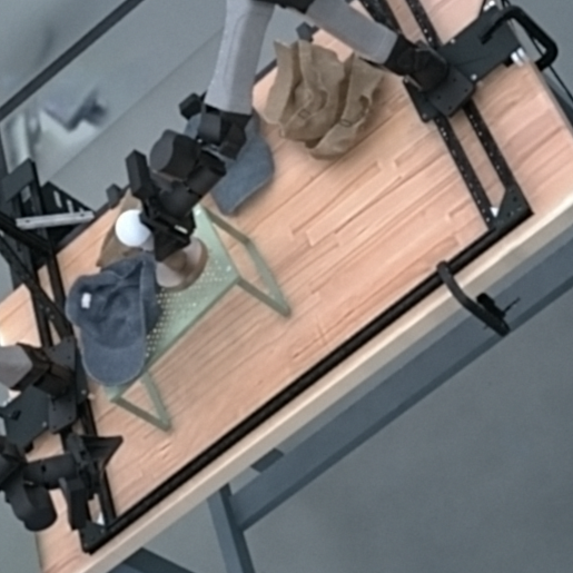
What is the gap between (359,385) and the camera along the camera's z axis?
3939 millimetres

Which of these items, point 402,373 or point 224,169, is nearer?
point 224,169

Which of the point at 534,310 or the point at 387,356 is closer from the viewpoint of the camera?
the point at 387,356

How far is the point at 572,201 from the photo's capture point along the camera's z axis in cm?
261.5

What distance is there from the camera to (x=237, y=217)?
3.128m

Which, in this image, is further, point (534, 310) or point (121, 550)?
point (534, 310)

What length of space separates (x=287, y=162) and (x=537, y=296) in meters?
0.591

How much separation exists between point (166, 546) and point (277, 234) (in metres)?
1.337

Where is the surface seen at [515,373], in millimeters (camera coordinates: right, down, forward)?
(500, 189, 3655)

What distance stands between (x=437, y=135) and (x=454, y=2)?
0.283 m

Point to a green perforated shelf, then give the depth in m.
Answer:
(200, 211), 2.954 m

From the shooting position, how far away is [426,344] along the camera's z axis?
386.1cm

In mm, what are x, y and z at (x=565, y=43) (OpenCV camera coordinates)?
(670, -582, 4006)

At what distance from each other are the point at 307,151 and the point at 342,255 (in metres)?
0.274

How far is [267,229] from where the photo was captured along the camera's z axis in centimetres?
305.6

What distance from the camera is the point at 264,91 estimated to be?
3.247 meters

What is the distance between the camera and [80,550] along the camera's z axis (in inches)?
117.81

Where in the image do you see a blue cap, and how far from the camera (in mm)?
[111,300], 2984 mm

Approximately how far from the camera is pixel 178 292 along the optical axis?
9.172 feet

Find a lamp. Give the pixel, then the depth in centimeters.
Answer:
[181, 275], 278.1 centimeters
